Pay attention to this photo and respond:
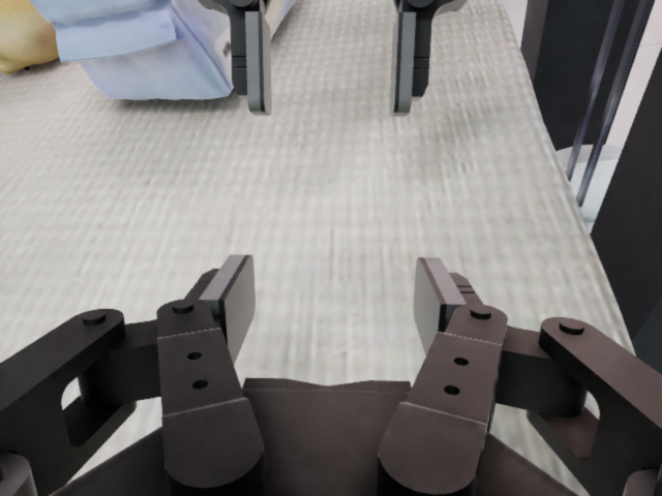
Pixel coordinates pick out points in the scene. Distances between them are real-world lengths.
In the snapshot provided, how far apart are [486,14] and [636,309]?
0.27 metres

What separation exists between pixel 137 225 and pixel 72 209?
0.05 meters

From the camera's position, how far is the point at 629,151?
1.356ft

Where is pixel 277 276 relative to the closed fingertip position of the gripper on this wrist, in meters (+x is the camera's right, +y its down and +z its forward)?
(-0.026, 0.000, 0.068)

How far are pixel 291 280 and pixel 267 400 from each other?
0.14 m

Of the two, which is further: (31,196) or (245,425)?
(31,196)

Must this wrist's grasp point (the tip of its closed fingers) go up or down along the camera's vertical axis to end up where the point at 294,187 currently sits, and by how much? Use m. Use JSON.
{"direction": "up", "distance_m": 0.046}

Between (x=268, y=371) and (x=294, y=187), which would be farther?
(x=294, y=187)

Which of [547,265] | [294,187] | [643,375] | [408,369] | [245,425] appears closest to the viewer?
[245,425]

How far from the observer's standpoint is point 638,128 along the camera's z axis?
0.40 meters

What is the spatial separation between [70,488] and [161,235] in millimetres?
200

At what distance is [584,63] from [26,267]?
0.79m

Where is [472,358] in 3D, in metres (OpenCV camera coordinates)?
(0.025, 0.020, 0.084)

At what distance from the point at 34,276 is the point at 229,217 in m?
0.10

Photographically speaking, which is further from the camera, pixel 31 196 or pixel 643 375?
pixel 31 196

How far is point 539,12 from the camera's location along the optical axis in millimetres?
726

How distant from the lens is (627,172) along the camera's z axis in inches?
16.46

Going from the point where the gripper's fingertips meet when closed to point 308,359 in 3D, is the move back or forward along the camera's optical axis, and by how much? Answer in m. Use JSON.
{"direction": "forward", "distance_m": 0.038}

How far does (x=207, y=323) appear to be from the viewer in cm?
10.6

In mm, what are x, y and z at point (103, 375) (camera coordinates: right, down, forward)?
(-50, 28, 106)

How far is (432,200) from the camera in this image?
9.39 inches

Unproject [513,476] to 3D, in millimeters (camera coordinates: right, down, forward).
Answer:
(26, 32, 67)

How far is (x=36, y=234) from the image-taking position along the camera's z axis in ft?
0.89

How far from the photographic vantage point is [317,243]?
0.23m

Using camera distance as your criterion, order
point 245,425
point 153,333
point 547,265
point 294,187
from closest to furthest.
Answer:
1. point 245,425
2. point 153,333
3. point 547,265
4. point 294,187

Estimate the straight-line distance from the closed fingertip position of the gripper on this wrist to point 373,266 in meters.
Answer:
0.07

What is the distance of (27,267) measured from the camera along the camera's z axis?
9.97 inches
